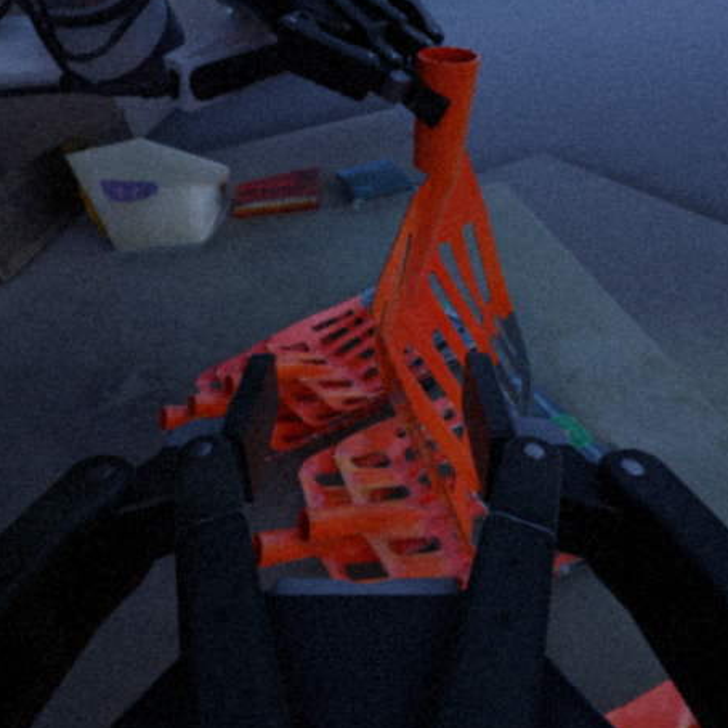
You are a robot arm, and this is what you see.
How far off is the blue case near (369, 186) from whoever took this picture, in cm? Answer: Around 160.8 cm.
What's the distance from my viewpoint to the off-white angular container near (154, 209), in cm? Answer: That's 150.4 cm.
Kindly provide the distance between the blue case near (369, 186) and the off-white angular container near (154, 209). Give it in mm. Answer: Roughly 716 mm in a straight line.
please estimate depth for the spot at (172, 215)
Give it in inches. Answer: The depth is 58.3 in.
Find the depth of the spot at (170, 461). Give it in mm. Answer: 112 mm or so.
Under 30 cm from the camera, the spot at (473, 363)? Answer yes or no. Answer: yes
